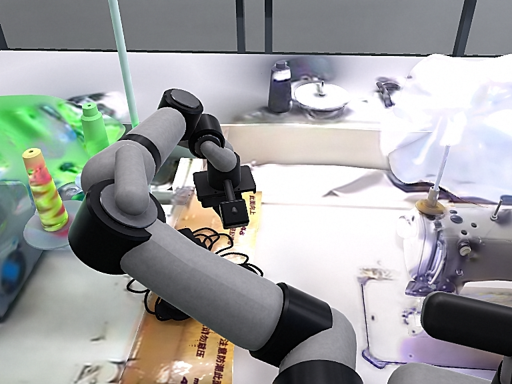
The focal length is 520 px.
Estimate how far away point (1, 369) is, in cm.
89.4
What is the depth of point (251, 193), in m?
1.257
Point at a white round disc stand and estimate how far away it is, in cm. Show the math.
Location: (315, 95)
Edges: (294, 90), (344, 108)
Apparent size = √((344 − 294)² + (108 − 90)²) = 53 px
Real size ≈ 16.3 cm
Depth = focal length × real size ÷ apparent size = 520 × 16.3 ÷ 53 = 159.9 cm
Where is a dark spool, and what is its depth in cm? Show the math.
Location: (276, 99)
Edges: (280, 60), (280, 113)
Apparent size = 113 − 60 = 53 px
Real size ≈ 15.4 cm
Depth = focal length × real size ÷ apparent size = 520 × 15.4 ÷ 53 = 151.1 cm
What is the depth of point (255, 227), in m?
1.157
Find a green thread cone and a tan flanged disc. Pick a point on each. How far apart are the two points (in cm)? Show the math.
Green thread cone: pixel (94, 126), depth ≈ 91.3 cm
Tan flanged disc: pixel (440, 210), depth ≈ 81.1 cm
Offset across the image ≈ 58.7 cm
Depth offset = 91.3 − 81.1 = 10.2 cm
Distance = √(offset across the image² + depth offset²) = √(58.7² + 10.2²) = 59.6 cm
